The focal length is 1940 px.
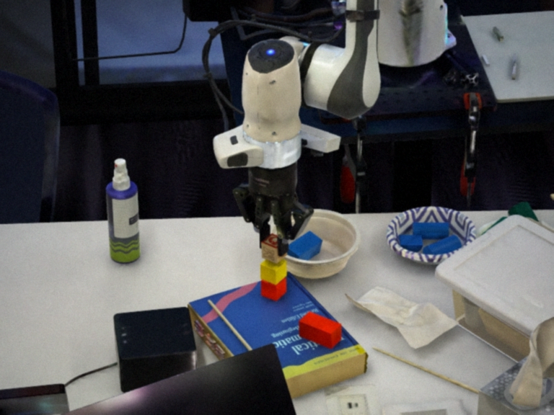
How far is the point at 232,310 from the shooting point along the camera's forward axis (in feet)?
9.971

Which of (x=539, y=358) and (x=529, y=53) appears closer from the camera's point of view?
(x=539, y=358)

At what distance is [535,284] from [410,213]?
371mm

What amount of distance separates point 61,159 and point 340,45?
1516 mm

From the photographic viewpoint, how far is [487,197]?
470.3 centimetres

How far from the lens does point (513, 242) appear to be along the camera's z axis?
304.1 centimetres

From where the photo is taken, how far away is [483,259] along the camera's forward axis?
9.876 ft

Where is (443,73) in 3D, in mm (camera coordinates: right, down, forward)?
(292, -235, 3408)

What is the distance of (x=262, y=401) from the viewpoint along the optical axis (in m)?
2.728

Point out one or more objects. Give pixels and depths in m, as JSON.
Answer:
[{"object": "white napkin", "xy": [421, 324], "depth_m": 3.044}, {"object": "spray bottle", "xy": [118, 202], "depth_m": 3.143}, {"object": "cube", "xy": [272, 256], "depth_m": 3.018}, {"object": "red block", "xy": [319, 333], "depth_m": 2.952}]

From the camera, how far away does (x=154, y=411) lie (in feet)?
8.754

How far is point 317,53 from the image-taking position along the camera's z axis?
2.881 m

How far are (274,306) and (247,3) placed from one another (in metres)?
0.752

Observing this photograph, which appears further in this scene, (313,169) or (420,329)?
(313,169)

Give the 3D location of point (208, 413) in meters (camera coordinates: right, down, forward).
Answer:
(-0.096, 0.286, 2.696)

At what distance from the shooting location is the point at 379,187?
15.551ft

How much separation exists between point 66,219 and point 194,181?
0.339 m

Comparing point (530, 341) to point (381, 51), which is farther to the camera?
point (381, 51)
